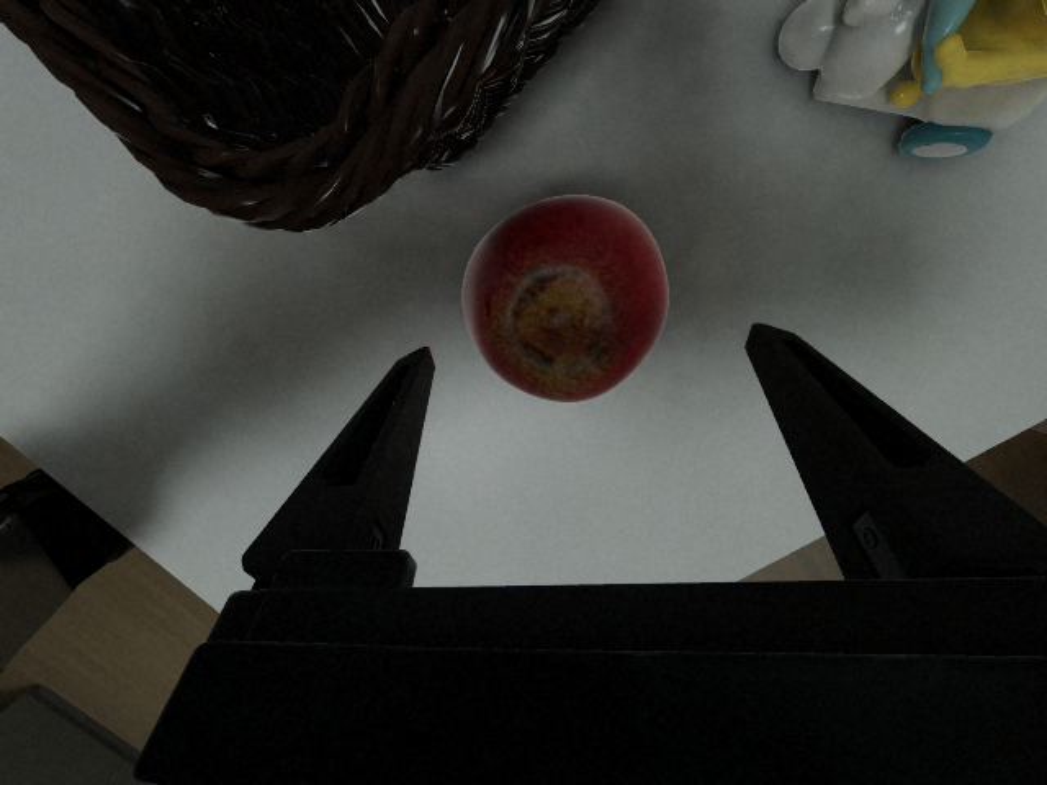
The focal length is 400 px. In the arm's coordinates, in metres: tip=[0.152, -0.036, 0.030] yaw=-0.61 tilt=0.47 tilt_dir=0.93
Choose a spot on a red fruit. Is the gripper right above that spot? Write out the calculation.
Red fruit: pixel (599, 273)
Spot straight below the gripper: (582, 339)
Gap right in the picture: about 0.006 m
Gap up in the picture: about 0.020 m
Picture right, in the arm's axes = (cos(yaw), sin(yaw)) = (cos(-0.61), sin(-0.61)) = (0.820, -0.573)
Picture up, in the arm's axes = (-sin(yaw), cos(yaw)) = (0.573, 0.820)
Move = gap right * picture right + gap up * picture up = 0.006 * (0.820, -0.573) + 0.020 * (0.573, 0.820) = (0.016, 0.013) m
New position = tip + move = (0.152, -0.036) + (0.016, 0.013) = (0.168, -0.023) m
Distance to move = sqrt(0.016^2 + 0.013^2) = 0.021 m
Lined up (within 0.02 m)? 0.021 >= 0.02, so no
